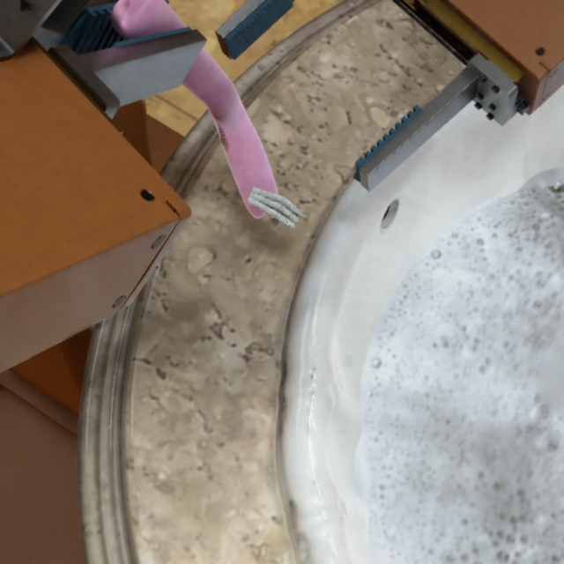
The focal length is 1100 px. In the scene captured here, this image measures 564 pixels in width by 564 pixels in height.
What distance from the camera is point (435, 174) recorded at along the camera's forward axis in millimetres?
726

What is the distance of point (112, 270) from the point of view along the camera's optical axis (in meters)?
0.292

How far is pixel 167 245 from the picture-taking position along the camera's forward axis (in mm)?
309

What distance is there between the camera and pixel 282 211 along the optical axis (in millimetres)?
537

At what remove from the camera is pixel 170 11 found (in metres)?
0.375

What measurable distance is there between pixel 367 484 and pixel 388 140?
0.274 meters

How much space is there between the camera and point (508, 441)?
0.718m

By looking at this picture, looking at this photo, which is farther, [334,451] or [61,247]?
[334,451]

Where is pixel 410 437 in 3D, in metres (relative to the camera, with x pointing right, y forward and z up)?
(0.084, 0.716, -0.102)

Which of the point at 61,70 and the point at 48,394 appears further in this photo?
the point at 48,394

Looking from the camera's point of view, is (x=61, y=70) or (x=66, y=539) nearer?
(x=61, y=70)

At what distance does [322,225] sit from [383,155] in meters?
0.173

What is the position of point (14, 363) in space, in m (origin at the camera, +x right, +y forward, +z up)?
(-0.071, 0.291, -0.022)

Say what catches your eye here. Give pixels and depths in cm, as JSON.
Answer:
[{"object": "pink brush handle", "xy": [224, 94], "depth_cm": 46.5}]

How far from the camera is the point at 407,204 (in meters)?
0.718

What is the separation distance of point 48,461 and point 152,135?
1.345ft

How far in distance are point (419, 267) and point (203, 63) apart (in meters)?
0.370

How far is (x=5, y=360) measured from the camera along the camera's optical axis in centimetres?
28.5
